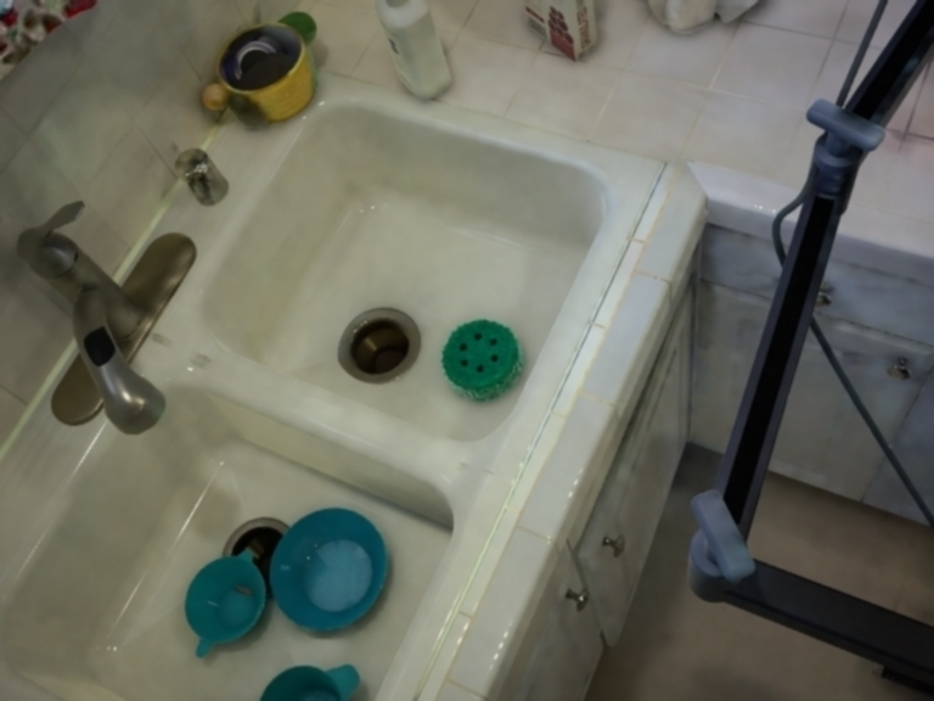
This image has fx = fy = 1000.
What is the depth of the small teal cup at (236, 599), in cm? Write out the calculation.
Actual size ≈ 9.5 cm
Edges: (186, 615), (264, 591)
Size in the image = √((264 − 186)² + (615 − 591)²) = 82 px
Distance = focal length × actual size / size in the image = 1000 × 9.5 / 82 = 115.9 cm
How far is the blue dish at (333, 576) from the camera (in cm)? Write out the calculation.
Actual size ≈ 14.4 cm
Edges: (328, 508), (328, 630)
Size in the image = 630 − 508 = 122 px
Distance = focal length × actual size / size in the image = 1000 × 14.4 / 122 = 118.0 cm
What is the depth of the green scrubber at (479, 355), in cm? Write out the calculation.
Actual size ≈ 10.4 cm
Edges: (461, 324), (502, 394)
Size in the image = √((502 − 461)² + (394 − 324)²) = 81 px
Distance = focal length × actual size / size in the image = 1000 × 10.4 / 81 = 128.4 cm
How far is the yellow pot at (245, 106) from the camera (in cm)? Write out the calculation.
Actual size ≈ 13.2 cm
Edges: (260, 24), (260, 126)
Size in the image = 126 − 24 = 102 px
Distance = focal length × actual size / size in the image = 1000 × 13.2 / 102 = 129.4 cm
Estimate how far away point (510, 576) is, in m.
0.978
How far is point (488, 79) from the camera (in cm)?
125.9
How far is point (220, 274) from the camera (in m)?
1.223
